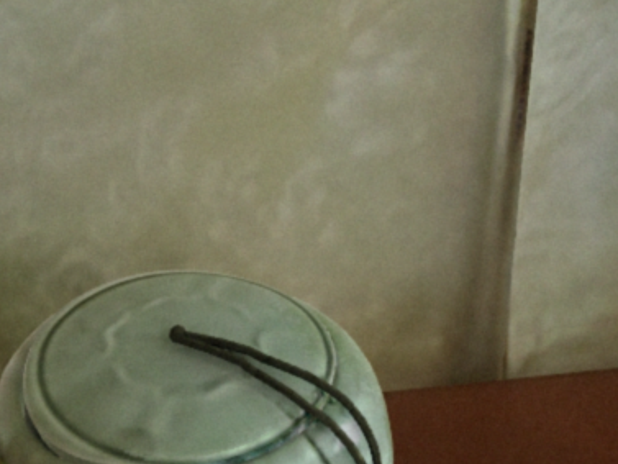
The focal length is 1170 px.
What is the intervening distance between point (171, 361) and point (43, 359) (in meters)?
0.042

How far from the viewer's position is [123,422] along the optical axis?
0.336m

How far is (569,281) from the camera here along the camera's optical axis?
521mm

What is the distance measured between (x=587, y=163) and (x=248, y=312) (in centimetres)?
18.5

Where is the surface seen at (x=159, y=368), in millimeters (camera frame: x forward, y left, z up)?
(351, 45, -41)

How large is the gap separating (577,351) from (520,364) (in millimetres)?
28

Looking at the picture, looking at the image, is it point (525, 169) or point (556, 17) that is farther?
point (525, 169)

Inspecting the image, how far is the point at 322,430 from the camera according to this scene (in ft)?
1.135

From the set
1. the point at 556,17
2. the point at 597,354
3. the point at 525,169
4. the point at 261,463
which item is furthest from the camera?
the point at 597,354

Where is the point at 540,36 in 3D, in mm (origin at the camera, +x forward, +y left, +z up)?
(454, -89, 75)

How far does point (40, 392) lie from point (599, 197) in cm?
26.3

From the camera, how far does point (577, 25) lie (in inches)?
18.03

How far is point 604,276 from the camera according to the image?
525 millimetres

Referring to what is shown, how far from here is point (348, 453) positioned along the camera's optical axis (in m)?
0.348

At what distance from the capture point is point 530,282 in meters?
0.515

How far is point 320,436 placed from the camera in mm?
344

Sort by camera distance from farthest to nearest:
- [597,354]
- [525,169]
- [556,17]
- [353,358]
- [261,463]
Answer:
[597,354]
[525,169]
[556,17]
[353,358]
[261,463]

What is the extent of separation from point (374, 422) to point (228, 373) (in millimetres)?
50

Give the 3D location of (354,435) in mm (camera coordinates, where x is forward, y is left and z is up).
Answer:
(353, -14, -61)

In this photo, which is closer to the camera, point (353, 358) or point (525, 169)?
point (353, 358)

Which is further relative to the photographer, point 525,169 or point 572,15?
point 525,169

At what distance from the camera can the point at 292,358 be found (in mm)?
362

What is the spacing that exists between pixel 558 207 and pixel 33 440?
0.836 ft
